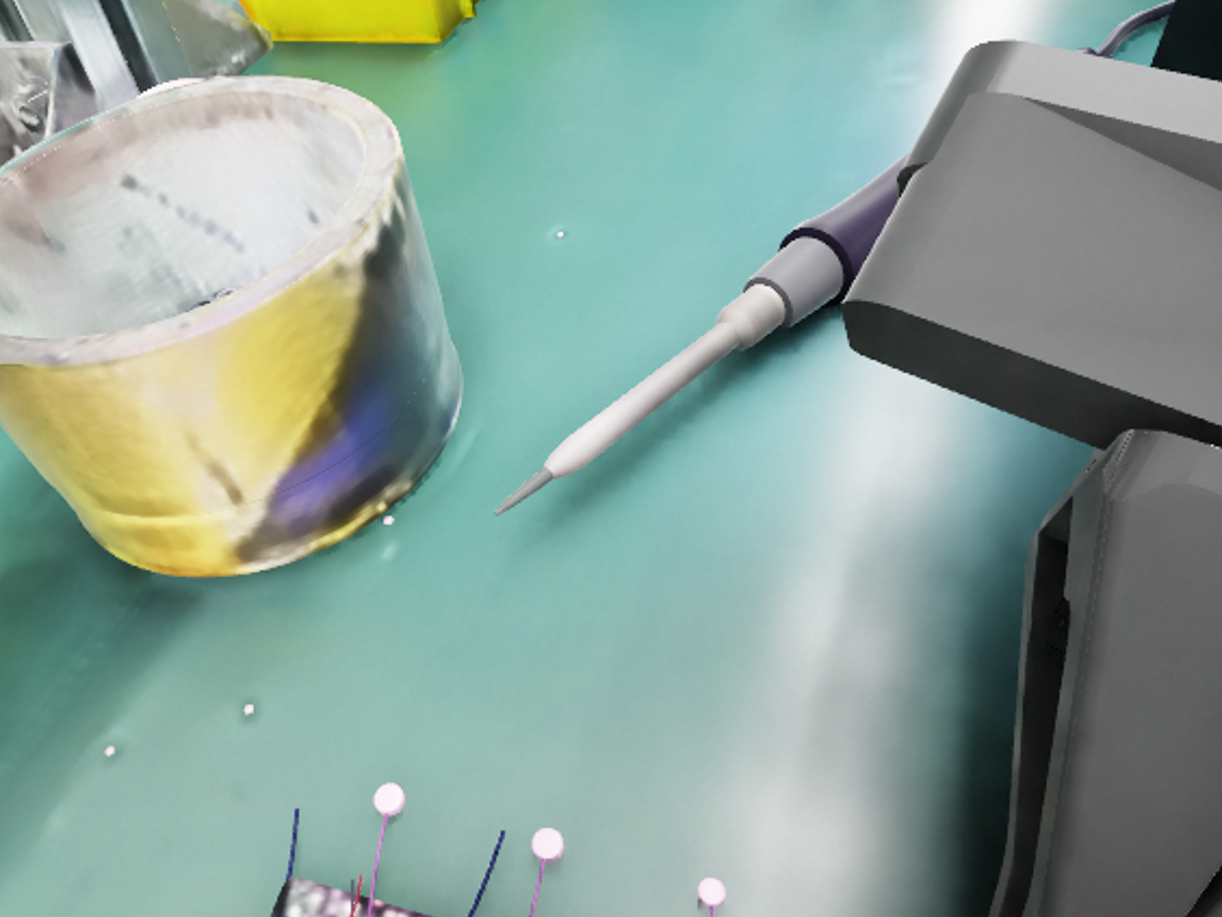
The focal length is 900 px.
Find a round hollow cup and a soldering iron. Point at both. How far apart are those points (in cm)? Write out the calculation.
Round hollow cup: pixel (124, 347), depth: about 13.5 cm
Soldering iron: pixel (828, 248), depth: about 18.6 cm
Offset across the image: about 12.9 cm
Depth offset = 18.6 - 13.5 = 5.1 cm
Total distance = sqrt(offset across the image^2 + depth offset^2) = sqrt(12.9^2 + 5.1^2) = 13.9 cm
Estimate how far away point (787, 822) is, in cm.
13.1
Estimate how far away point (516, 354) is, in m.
0.21
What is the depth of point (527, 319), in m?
0.21
